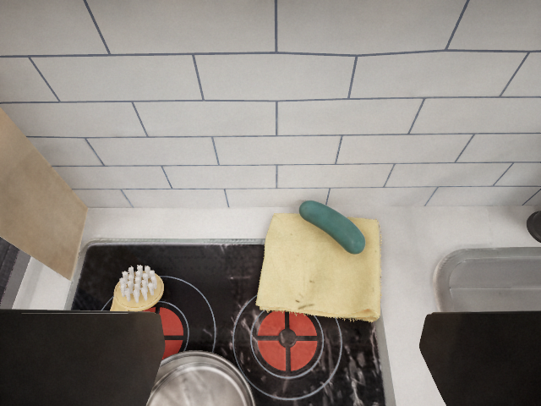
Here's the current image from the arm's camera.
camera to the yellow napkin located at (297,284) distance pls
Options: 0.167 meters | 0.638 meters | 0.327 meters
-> 0.327 meters
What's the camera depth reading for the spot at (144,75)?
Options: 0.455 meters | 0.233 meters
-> 0.233 meters
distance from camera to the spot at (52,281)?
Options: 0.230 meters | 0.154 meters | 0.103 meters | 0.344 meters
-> 0.344 meters
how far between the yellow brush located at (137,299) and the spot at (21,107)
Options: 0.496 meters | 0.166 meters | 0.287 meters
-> 0.166 meters
